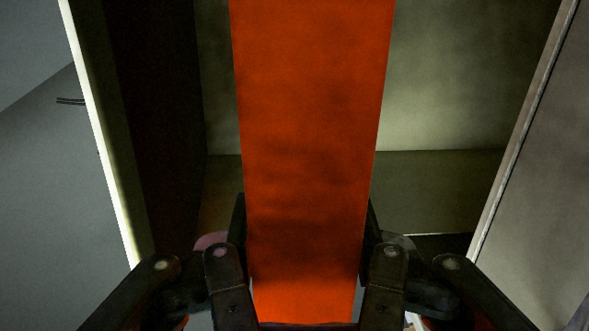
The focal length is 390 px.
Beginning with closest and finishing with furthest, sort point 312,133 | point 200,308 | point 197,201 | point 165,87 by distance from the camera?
point 312,133 → point 200,308 → point 165,87 → point 197,201

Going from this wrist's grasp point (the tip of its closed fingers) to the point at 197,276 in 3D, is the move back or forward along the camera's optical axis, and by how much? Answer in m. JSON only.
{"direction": "back", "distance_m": 0.050}

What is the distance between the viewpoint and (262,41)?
101 mm

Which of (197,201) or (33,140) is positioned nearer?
(197,201)

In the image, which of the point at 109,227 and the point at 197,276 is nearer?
the point at 197,276

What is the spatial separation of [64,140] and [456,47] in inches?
62.74

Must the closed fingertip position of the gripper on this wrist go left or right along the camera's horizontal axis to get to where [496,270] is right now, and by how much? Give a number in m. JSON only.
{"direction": "right", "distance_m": 0.113}

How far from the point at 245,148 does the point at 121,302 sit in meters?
0.058

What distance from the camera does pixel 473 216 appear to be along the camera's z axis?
1.440 ft

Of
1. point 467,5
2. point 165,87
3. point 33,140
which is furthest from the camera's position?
point 33,140

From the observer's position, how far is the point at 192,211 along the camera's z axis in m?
0.385

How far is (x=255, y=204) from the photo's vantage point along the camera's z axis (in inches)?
5.18

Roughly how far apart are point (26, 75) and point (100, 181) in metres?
1.216

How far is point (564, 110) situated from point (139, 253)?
0.232 m

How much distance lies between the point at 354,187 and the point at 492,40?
17.79 inches

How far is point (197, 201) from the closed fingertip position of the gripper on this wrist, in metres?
0.259

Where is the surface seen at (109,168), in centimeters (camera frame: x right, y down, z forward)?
(-9.4, 0.2, 19.9)

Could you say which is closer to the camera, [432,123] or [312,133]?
[312,133]

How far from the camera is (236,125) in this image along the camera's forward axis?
51.1 centimetres

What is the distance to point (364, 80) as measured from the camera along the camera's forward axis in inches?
4.22

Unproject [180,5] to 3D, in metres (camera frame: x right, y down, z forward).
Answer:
(-0.101, -0.143, 0.349)

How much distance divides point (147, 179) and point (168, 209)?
0.191ft

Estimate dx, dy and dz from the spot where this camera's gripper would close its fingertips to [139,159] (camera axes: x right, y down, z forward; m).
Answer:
(-0.086, -0.023, 0.025)

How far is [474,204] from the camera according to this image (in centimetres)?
45.8

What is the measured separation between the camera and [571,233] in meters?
0.173

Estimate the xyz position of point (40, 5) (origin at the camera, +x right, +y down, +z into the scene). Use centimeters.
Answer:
(-36.0, -22.6, 55.8)

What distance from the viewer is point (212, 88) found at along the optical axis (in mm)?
481
